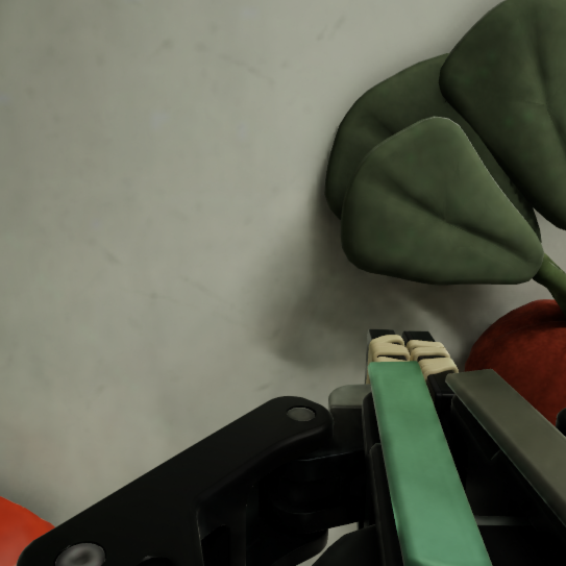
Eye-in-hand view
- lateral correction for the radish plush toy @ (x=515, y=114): 0.05 m to the right.
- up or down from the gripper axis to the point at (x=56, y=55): Up.
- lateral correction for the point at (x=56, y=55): 0.10 m to the left.
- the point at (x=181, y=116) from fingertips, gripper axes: 0.06 m to the left / 0.06 m up / 0.05 m forward.
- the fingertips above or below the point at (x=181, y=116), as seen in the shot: Below.
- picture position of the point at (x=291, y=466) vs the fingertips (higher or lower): Lower.
